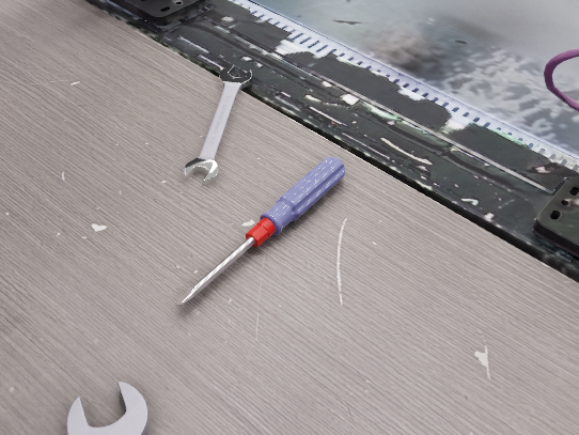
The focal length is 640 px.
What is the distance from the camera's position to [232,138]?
543 millimetres

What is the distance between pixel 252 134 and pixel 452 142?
0.567ft

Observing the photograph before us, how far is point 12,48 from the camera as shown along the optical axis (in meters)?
0.63

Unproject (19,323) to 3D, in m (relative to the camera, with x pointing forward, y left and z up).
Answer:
(0.410, 0.170, -0.067)

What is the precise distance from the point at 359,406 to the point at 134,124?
31.5cm

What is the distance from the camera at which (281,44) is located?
0.64 m

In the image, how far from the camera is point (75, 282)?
1.421 ft

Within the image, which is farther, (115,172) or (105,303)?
(115,172)

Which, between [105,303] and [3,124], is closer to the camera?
[105,303]

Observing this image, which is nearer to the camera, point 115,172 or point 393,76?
point 115,172

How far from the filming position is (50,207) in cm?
48.2

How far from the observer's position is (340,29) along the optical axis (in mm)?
680

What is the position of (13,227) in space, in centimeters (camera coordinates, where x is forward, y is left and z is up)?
(46.7, 19.7, -0.7)

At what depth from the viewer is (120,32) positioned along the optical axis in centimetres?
65.5

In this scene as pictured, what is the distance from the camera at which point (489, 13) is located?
0.71 meters

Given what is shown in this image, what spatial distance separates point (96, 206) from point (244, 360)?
0.576ft

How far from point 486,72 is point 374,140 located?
16.8cm
